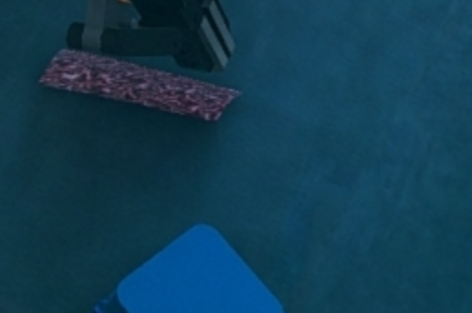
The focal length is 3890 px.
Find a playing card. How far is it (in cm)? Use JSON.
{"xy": [81, 68], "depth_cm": 181.3}
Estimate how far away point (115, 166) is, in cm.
182.4
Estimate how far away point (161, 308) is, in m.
1.73
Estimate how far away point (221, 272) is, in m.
1.75
